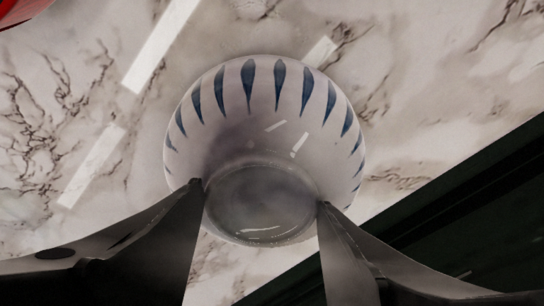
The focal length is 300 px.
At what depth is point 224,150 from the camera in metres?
0.136

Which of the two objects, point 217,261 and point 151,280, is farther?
point 217,261

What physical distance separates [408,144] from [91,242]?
17.0 centimetres

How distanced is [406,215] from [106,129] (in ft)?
0.719

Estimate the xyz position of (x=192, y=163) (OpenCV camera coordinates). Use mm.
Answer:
(-37, 5, 143)

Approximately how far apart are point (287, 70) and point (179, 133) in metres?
0.059

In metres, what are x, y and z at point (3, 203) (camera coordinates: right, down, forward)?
(-0.193, 0.036, 0.219)

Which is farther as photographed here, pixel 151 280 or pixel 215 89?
pixel 215 89

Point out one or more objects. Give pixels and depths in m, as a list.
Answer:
- white bowl (266, 183): 0.141 m

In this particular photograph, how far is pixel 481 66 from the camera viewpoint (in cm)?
15.9

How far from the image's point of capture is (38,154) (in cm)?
19.5

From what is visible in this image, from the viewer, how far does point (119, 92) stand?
0.559 feet

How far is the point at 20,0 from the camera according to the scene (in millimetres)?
103

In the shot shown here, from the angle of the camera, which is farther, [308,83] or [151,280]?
[308,83]

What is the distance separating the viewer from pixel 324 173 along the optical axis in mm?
142

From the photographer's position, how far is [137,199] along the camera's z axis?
215 millimetres

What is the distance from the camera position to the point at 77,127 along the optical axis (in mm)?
184

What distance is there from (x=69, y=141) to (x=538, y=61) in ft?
0.878
